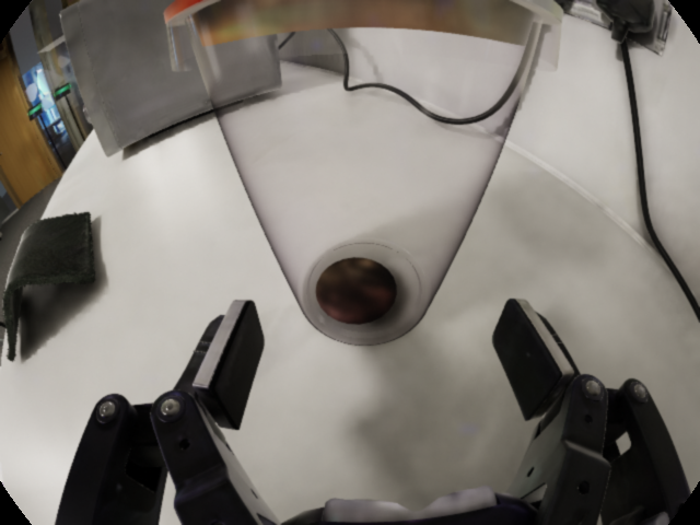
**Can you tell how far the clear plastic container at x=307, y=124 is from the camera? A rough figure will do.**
The z-distance from the camera to the clear plastic container at x=307, y=124 is 4 centimeters.

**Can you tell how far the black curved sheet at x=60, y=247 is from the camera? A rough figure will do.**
The z-distance from the camera to the black curved sheet at x=60, y=247 is 15 centimeters.

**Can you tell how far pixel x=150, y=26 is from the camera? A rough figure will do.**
The z-distance from the camera to pixel x=150, y=26 is 21 centimeters.

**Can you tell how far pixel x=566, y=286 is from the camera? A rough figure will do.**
The z-distance from the camera to pixel x=566, y=286 is 15 centimeters.

